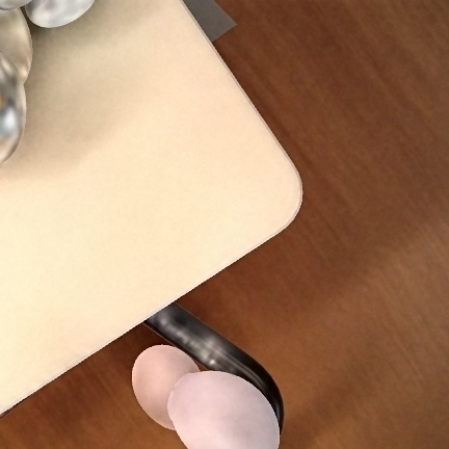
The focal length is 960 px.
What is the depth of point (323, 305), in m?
0.276
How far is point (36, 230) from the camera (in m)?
0.177
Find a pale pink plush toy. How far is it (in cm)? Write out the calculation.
Pixel: (229, 402)
Edge pixels: (132, 375), (279, 442)
Size in pixels = √((279 - 132)² + (442 - 375)²) = 162 px
Real size ≈ 2.3 cm
Depth = focal length · real size / size in pixels = 960 · 2.3 / 162 = 13.6 cm
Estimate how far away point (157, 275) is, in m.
0.176
